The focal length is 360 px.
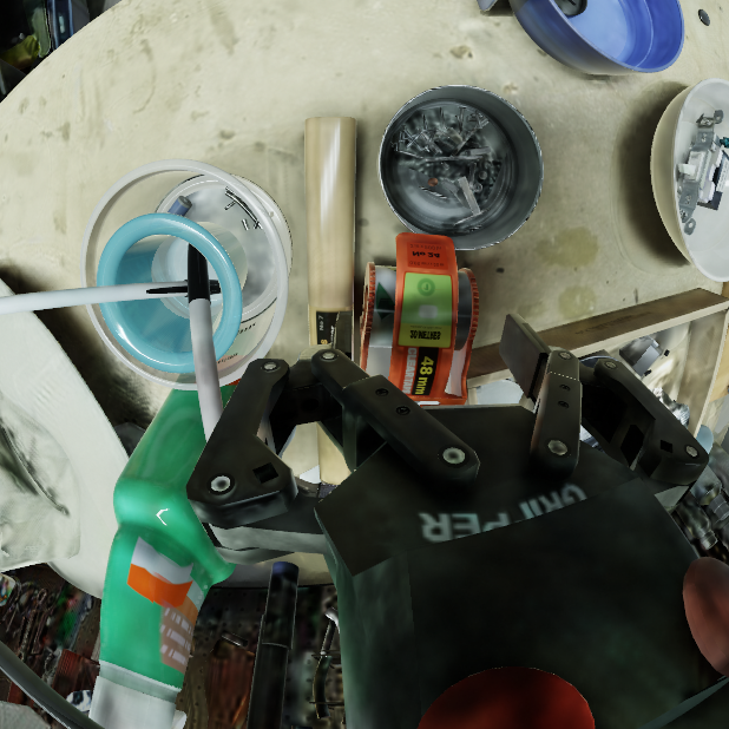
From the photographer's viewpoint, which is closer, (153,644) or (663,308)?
(153,644)

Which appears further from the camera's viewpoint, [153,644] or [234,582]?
[234,582]

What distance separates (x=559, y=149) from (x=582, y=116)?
0.030 m

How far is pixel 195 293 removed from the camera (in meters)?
0.168

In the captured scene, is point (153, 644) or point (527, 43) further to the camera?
point (527, 43)

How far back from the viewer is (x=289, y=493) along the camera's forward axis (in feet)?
0.241

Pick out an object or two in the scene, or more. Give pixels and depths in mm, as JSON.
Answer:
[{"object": "round metal tin", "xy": [511, 192], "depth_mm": 187}]

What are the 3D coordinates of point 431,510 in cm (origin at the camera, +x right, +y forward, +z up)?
(1.3, 6.9, -2.9)

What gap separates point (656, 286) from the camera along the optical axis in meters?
0.218

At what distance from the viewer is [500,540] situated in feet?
0.138

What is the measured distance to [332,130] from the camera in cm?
15.4

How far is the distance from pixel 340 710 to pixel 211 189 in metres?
0.490

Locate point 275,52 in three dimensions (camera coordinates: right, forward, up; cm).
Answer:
(-5.0, 14.5, 17.3)

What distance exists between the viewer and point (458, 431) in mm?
90

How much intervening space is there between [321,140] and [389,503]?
0.167 meters

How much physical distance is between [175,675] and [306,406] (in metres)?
0.123

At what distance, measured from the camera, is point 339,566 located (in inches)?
2.54

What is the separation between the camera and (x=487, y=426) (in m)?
0.091
